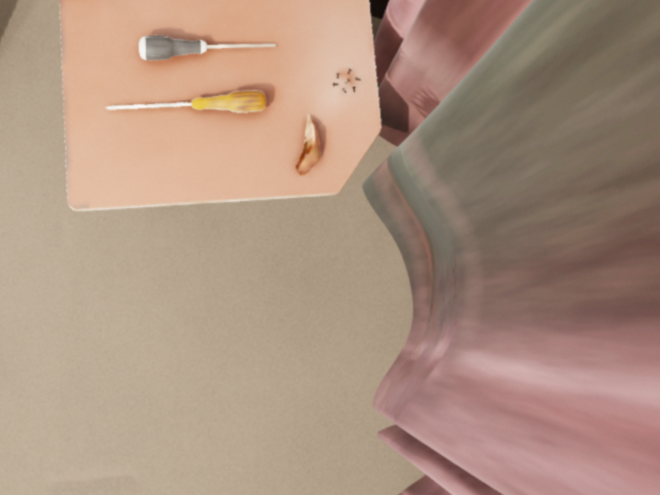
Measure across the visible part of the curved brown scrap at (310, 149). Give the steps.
True span ≈ 6.8 cm
Opposite edges: (304, 176), (316, 127)
Span in pixels = sqrt((316 - 304)^2 + (176 - 127)^2) = 50 px
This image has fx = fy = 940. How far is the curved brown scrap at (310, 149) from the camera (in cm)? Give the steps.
Distance from the camera = focal length * true span / span in pixels = 940 * 6.8 / 50 = 127.8 cm
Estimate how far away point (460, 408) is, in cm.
103.5
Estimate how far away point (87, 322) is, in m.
1.709
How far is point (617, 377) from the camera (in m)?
0.646
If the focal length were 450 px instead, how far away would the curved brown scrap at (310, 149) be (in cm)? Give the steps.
Distance from the camera = focal length * true span / span in pixels = 450 * 6.8 / 50 = 61.2 cm
